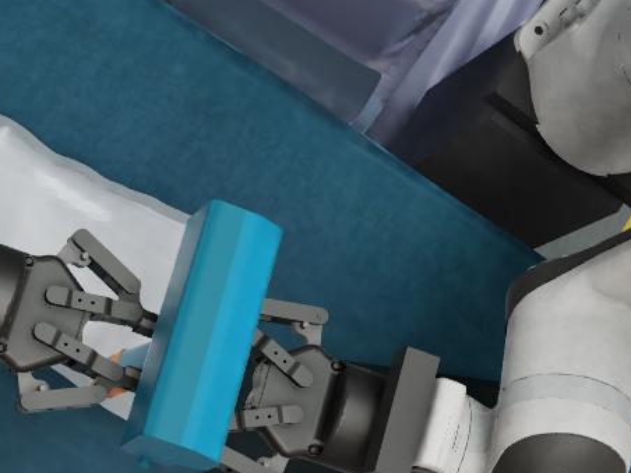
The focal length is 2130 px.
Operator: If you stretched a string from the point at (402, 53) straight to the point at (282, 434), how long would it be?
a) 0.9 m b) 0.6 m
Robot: b
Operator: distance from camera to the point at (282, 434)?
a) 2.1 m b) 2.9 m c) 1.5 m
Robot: c
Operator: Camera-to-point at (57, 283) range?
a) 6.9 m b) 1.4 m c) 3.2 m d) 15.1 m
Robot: b
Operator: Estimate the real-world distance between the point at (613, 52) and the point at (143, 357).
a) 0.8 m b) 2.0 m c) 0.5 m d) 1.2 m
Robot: c
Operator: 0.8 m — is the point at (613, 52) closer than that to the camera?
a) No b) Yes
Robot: a
